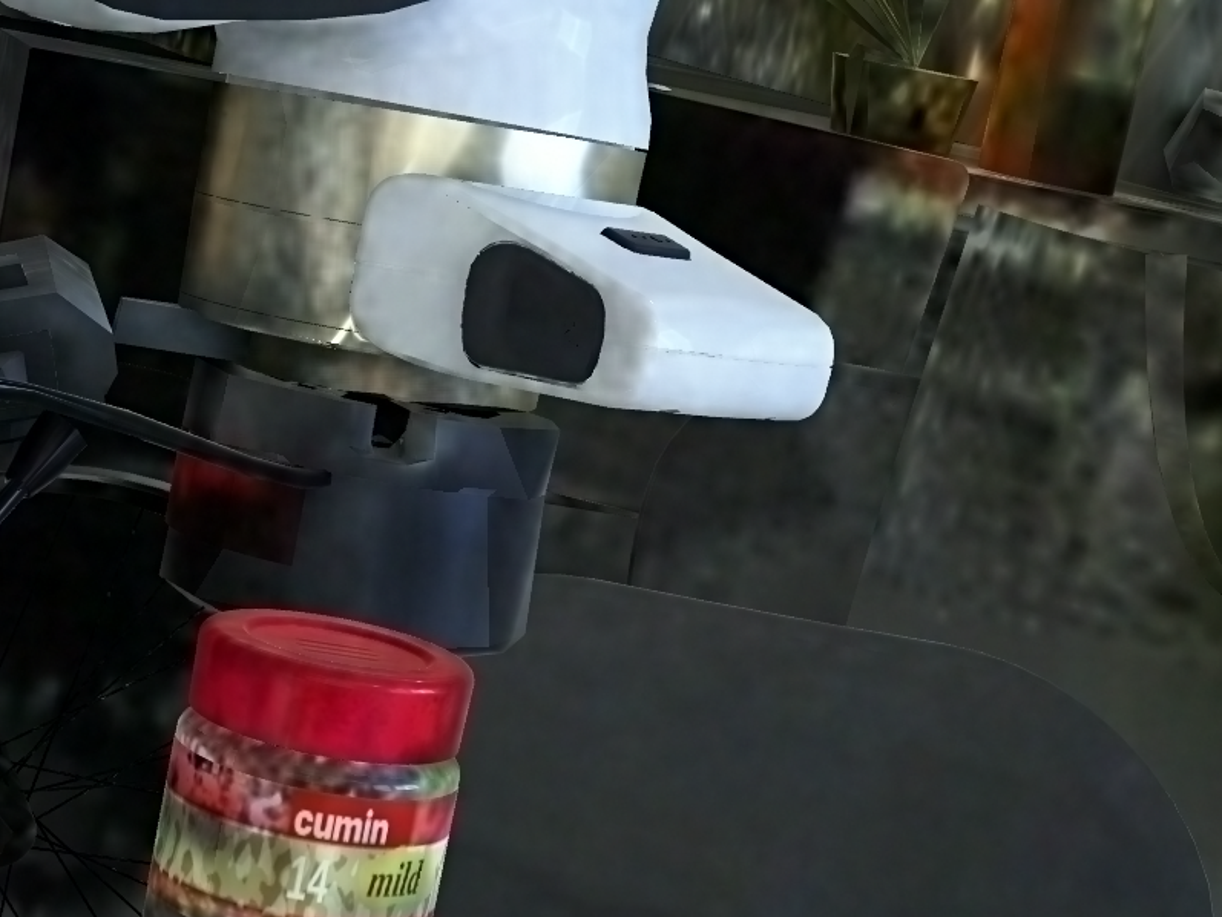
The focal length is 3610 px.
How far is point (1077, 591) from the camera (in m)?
2.097
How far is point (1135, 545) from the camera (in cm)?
207.9
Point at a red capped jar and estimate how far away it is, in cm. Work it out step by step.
Position in the image: (255, 841)
Edge pixels: (155, 839), (436, 893)
Apparent span = sqrt((436 - 155)^2 + (893 - 839)^2) = 286 px
Actual span: about 4.5 cm
Distance = focal length * actual span / apparent span = 3610 * 4.5 / 286 = 56.8 cm
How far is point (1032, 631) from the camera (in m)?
2.114
